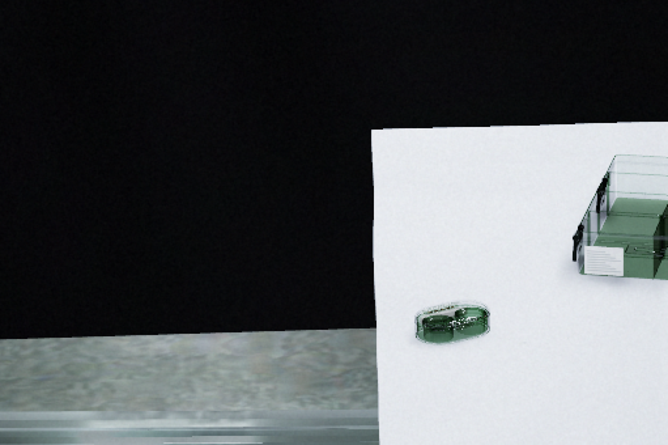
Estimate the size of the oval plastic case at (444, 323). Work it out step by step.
True span ≈ 6.0 cm
Opposite edges: (415, 330), (489, 314)
Span in the image = √((489 - 415)² + (330 - 314)²) = 76 px
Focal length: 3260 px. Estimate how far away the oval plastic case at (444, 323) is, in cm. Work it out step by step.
Distance from the camera = focal length · true span / span in the image = 3260 · 6.0 / 76 = 257.4 cm
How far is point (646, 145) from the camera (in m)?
2.98
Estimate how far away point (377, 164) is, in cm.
296.6
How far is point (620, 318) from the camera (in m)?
2.60
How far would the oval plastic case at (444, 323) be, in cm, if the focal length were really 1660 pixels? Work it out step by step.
Distance from the camera = focal length · true span / span in the image = 1660 · 6.0 / 76 = 131.1 cm
